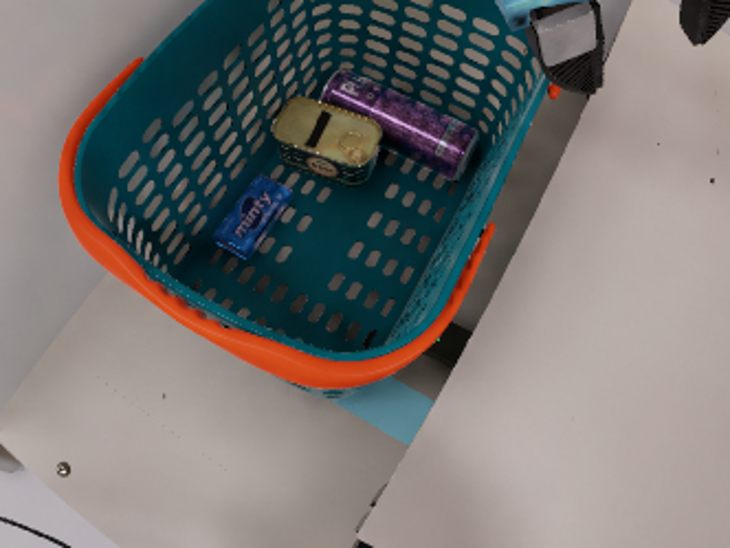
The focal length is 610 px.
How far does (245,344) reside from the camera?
0.320 meters

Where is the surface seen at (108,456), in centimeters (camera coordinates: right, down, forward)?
(-21.5, 15.6, 47.1)

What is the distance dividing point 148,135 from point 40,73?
15.4 centimetres

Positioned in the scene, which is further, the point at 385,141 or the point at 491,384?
the point at 385,141

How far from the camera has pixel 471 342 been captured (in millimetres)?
384

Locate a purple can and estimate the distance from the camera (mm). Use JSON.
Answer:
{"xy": [427, 150], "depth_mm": 569}

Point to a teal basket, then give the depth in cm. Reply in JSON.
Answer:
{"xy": [86, 205], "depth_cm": 35.1}

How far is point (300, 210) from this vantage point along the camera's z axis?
1.905 feet

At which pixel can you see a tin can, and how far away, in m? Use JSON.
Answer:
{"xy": [350, 141], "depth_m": 0.559}

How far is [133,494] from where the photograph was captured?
1.511 feet

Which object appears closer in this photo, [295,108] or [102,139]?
[102,139]

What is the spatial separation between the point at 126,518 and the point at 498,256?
1.344ft

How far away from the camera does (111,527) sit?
44.7 centimetres

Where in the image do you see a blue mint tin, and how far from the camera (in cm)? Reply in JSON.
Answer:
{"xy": [247, 214], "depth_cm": 55.5}

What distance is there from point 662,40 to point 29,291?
0.622 meters

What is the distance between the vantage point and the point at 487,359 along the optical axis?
0.380 m

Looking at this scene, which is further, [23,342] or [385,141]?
[385,141]

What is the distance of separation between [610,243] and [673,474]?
171 mm

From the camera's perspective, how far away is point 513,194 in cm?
61.0

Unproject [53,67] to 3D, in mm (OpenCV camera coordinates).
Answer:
(-202, -130, 344)

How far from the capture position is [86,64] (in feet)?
1.220
